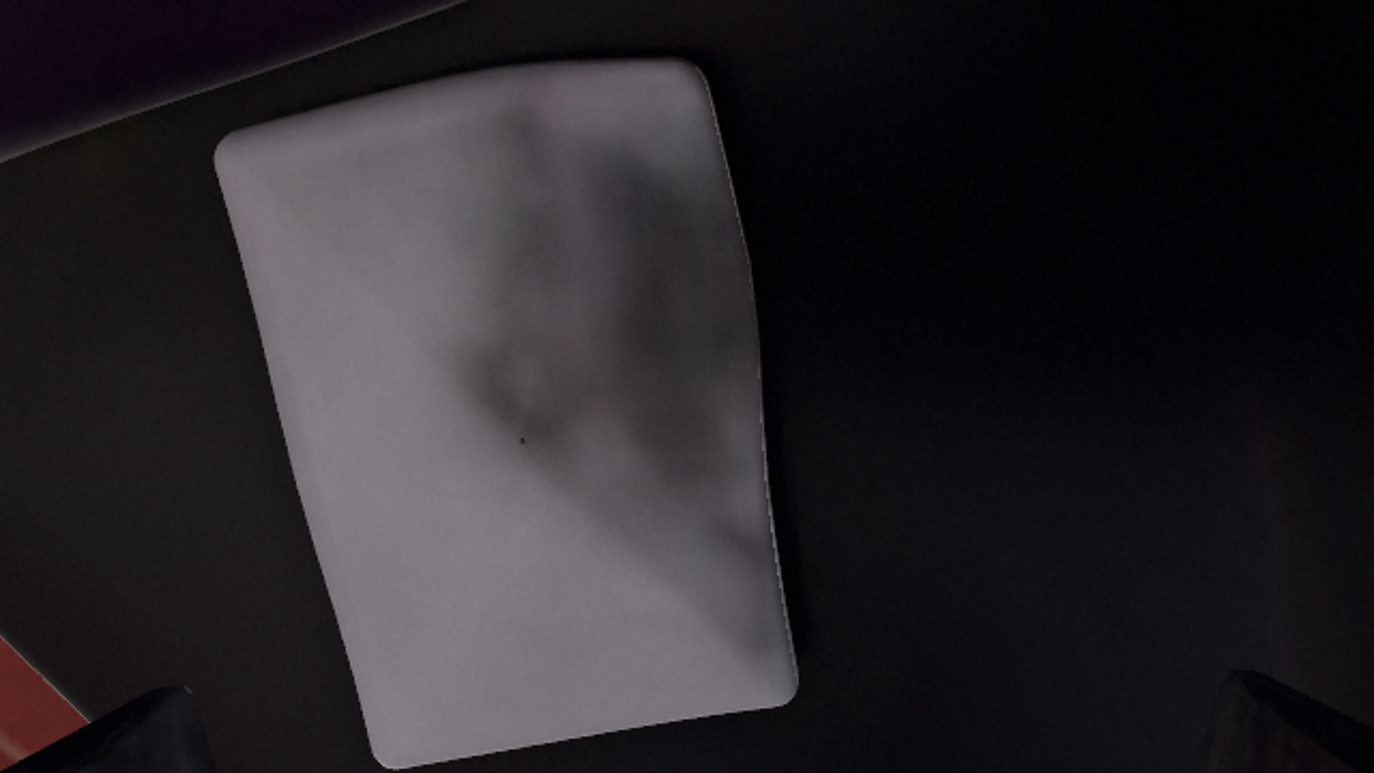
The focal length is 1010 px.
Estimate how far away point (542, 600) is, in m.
0.206
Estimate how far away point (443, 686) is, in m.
0.210
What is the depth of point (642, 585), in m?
0.206
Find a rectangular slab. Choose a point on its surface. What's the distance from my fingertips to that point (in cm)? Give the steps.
Where the fingertips would meet: at (698, 739), depth ≈ 9.6 cm
Rectangular slab: at (580, 351), depth ≈ 19.4 cm
Ahead = object depth - fingertip depth = 19.4 - 9.6 = 9.8 cm
Right of the fingertips ≈ -2.2 cm
Down from the fingertips ≈ -4.0 cm
Straight-line distance = √(ahead² + right² + down²) = √(9.8² + (-2.2)² + (-4.0)²) = 10.8 cm
